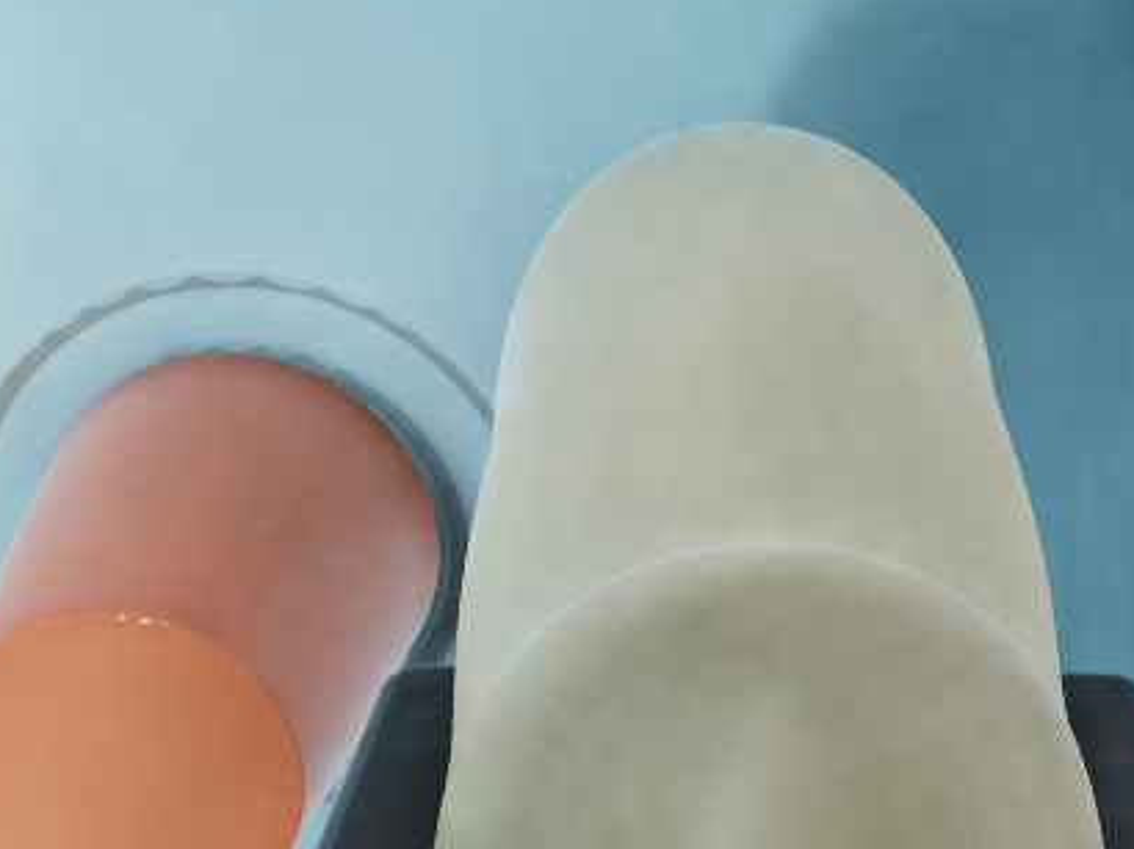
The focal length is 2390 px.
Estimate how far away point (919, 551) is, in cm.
10.0
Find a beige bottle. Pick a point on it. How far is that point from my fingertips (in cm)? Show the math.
Where the fingertips would meet: pixel (761, 832), depth: about 12.3 cm
Beige bottle: pixel (806, 537), depth: about 9.8 cm
Ahead = object depth - fingertip depth = 9.8 - 12.3 = -2.5 cm
Right of the fingertips: about 0.2 cm
Down from the fingertips: about -1.4 cm
Straight-line distance = sqrt(ahead^2 + right^2 + down^2) = sqrt((-2.5)^2 + 0.2^2 + (-1.4)^2) = 2.9 cm
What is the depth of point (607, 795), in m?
0.087
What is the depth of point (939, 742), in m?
0.088
